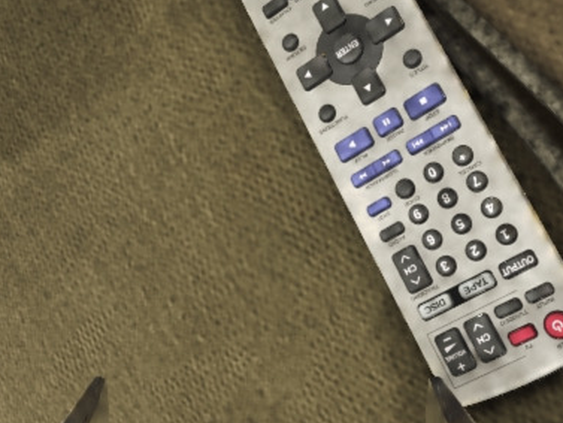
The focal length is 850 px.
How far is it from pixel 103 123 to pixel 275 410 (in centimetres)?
12.9

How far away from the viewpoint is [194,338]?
31.4 centimetres

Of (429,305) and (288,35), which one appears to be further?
(288,35)

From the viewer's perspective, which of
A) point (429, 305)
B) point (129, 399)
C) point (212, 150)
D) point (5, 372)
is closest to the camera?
point (429, 305)

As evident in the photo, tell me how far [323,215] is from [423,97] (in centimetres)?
5.4

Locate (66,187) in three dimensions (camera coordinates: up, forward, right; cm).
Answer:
(1.0, 34.4, -8.7)

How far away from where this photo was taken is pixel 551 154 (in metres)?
0.258

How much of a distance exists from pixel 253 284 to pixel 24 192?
11.8cm

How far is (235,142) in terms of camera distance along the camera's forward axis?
0.305m

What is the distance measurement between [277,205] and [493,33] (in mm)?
91

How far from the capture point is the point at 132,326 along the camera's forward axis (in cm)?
32.9

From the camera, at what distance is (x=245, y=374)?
30.3cm

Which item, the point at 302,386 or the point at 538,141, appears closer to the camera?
the point at 538,141

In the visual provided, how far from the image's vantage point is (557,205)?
0.258m

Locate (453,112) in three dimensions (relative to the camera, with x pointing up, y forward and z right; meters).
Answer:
(0.030, 0.258, 0.052)

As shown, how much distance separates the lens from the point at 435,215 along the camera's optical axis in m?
0.260

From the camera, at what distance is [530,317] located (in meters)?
0.247
